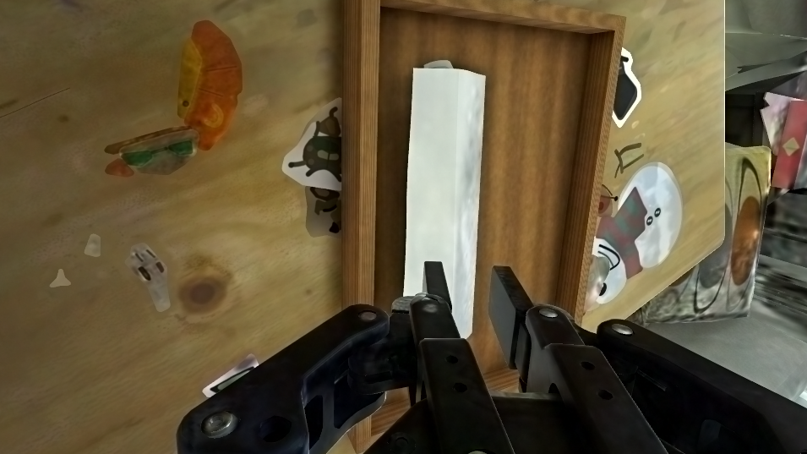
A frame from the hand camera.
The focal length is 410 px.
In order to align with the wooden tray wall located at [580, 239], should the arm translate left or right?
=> Right.
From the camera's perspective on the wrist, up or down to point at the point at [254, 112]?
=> Up.
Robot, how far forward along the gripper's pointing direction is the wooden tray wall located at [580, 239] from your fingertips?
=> 98 mm.
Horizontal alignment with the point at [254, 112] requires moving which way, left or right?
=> Left.
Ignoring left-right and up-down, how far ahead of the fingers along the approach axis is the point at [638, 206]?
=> 158 mm.
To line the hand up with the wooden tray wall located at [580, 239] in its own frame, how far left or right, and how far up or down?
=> 86 mm right, then 12 mm down.
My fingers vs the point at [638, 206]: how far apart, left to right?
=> 153 mm right.
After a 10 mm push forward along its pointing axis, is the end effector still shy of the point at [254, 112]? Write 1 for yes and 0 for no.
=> 1
